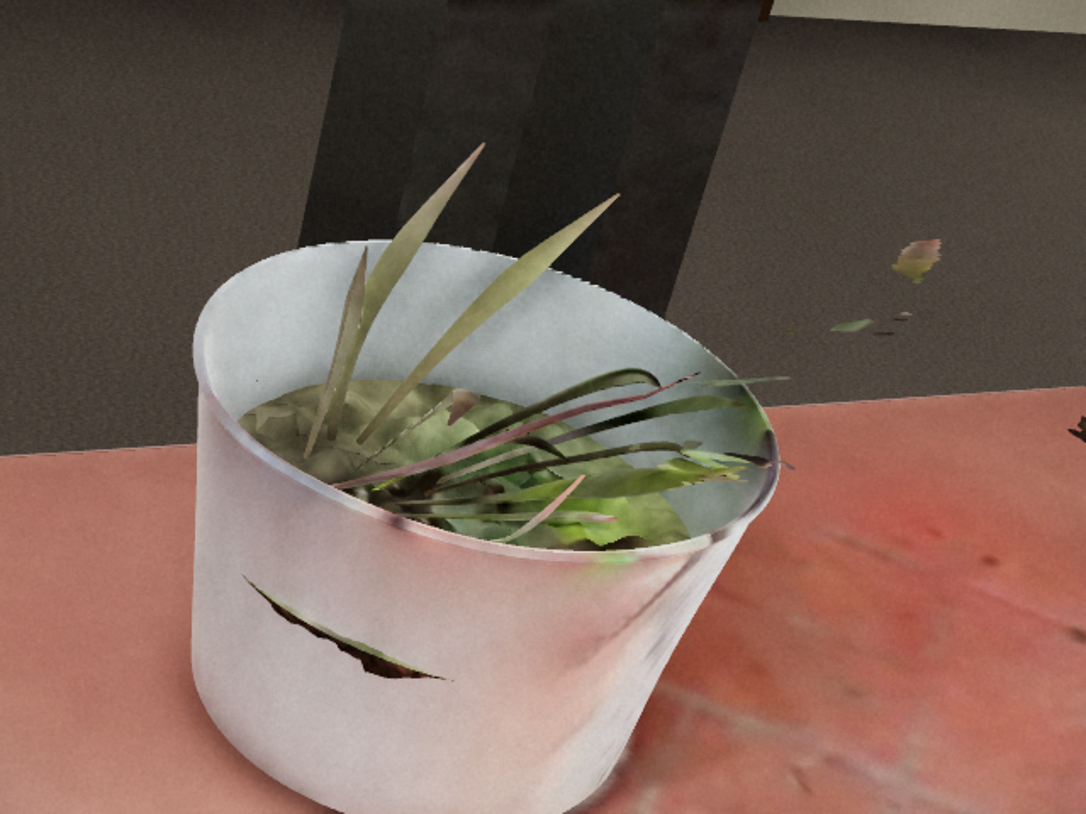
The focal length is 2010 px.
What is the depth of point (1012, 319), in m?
2.491
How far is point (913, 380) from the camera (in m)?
2.278
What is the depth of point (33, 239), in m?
2.058
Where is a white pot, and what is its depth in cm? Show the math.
Location: (370, 312)
Edges: (195, 334), (684, 630)
Span in the image = √((684 - 195)² + (630 - 334)²) = 572 px
Real span ≈ 11.2 cm
Distance from the camera = focal length · real span / span in the image = 2010 · 11.2 / 572 = 39.4 cm
